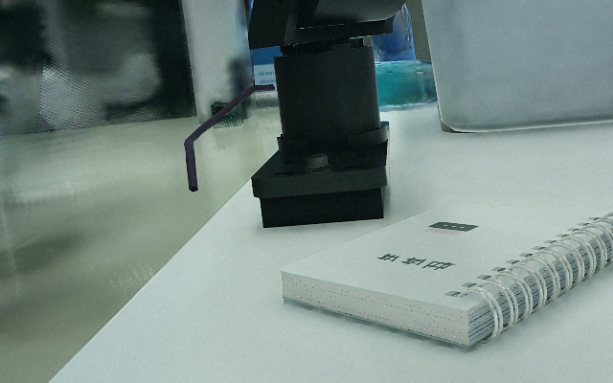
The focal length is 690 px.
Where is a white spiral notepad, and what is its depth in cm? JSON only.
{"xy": [420, 289], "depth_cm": 21.4}
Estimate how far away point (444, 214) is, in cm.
29.9
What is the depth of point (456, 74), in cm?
58.4
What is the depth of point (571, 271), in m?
0.23
